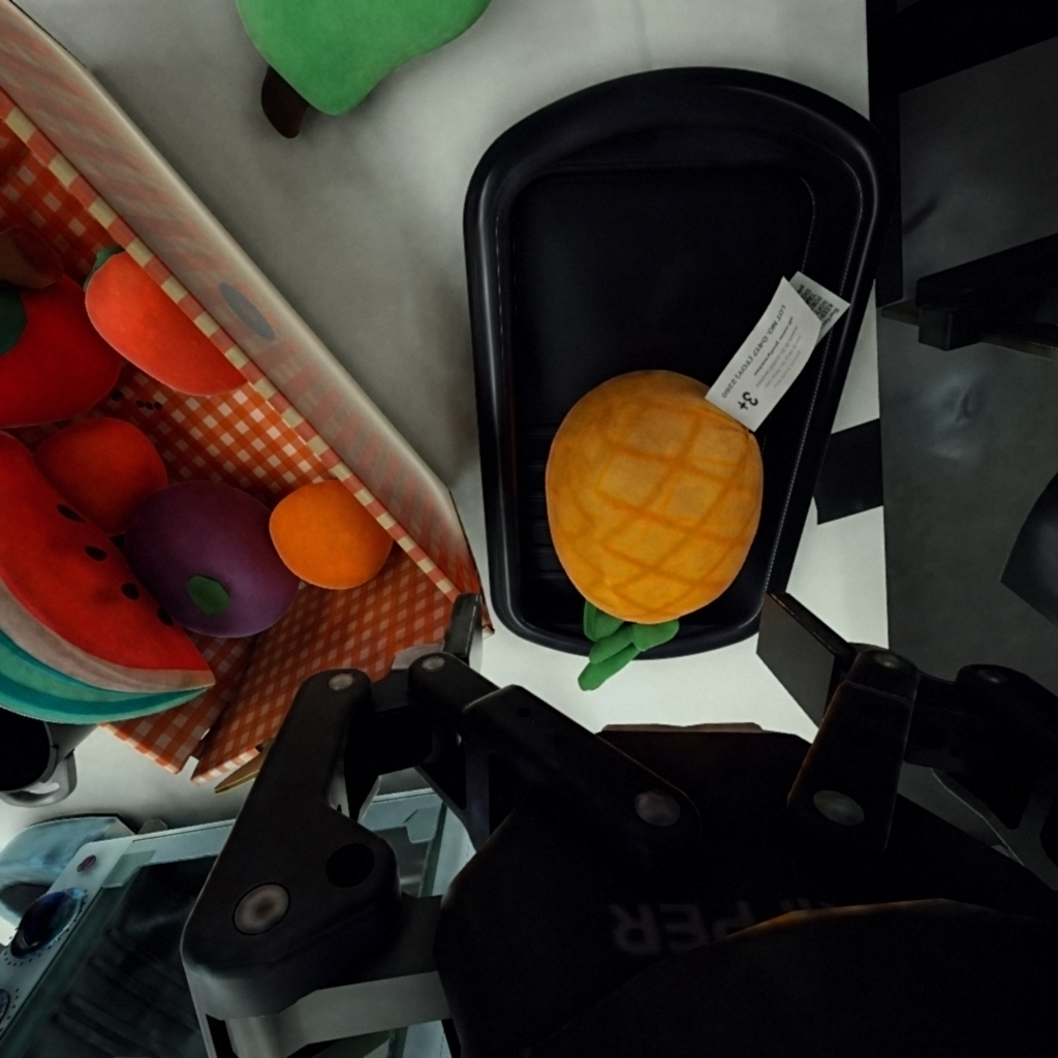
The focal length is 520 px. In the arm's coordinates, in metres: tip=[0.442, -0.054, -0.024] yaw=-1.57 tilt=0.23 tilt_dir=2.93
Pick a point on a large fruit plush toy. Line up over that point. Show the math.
Large fruit plush toy: pixel (676, 440)
Spot straight below the gripper: (606, 565)
Offset right in the picture ≈ 0.019 m
Offset up in the picture ≈ 0.047 m
Picture right, in the arm's axes = (cos(yaw), sin(yaw)) = (cos(-1.57), sin(-1.57)) = (0.001, -1.000)
Picture up, in the arm's axes = (-sin(yaw), cos(yaw)) = (1.000, 0.001)
Move = offset right × picture right + offset up × picture up = 0.019 × (0.001, -1.000) + 0.047 × (1.000, 0.001) = (0.047, -0.019) m
Goal = tip + move = (0.442, -0.054) + (0.047, -0.019) = (0.489, -0.073) m
Length of the move = √(0.047² + (-0.019)²) = 0.051 m
Lined up before the move (within 0.02 m)? 0.051 ≥ 0.02, so no
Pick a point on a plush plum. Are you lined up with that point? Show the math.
Plush plum: pixel (207, 577)
Spot straight below the gripper: (606, 565)
Offset right in the picture ≈ -0.168 m
Offset up in the picture ≈ -0.024 m
Picture right, in the arm's axes = (cos(yaw), sin(yaw)) = (cos(-1.57), sin(-1.57)) = (0.001, -1.000)
Picture up, in the arm's axes = (-sin(yaw), cos(yaw)) = (1.000, 0.001)
Move = offset right × picture right + offset up × picture up = -0.168 × (0.001, -1.000) + (-0.024) × (1.000, 0.001) = (-0.024, 0.168) m
Goal = tip + move = (0.442, -0.054) + (-0.024, 0.168) = (0.418, 0.114) m
Length of the move = √((-0.024)² + 0.168²) = 0.170 m
Lined up (within 0.02 m)? 0.170 ≥ 0.02, so no
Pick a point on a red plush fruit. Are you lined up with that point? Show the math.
Red plush fruit: pixel (86, 471)
Spot straight below the gripper: (606, 565)
Offset right in the picture ≈ -0.217 m
Offset up in the picture ≈ 0.016 m
Picture right, in the arm's axes = (cos(yaw), sin(yaw)) = (cos(-1.57), sin(-1.57)) = (0.001, -1.000)
Picture up, in the arm's axes = (-sin(yaw), cos(yaw)) = (1.000, 0.001)
Move = offset right × picture right + offset up × picture up = -0.217 × (0.001, -1.000) + 0.016 × (1.000, 0.001) = (0.016, 0.217) m
Goal = tip + move = (0.442, -0.054) + (0.016, 0.217) = (0.458, 0.163) m
Length of the move = √(0.016² + 0.217²) = 0.218 m
Lined up (within 0.02 m)? 0.218 ≥ 0.02, so no
